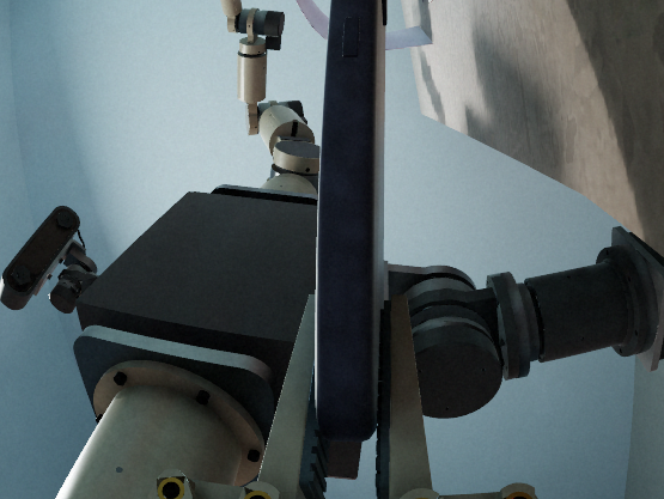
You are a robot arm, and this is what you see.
Please tell me the depth of the smartphone at x=346, y=92 as seen from the camera. Measure in mm. Answer: 105
What is the direct line distance between point x=54, y=244 and the smartphone at x=346, y=92? Measure in mm. Answer: 554
What distance is point x=199, y=457 from the camera at? Measure in mm. Answer: 301
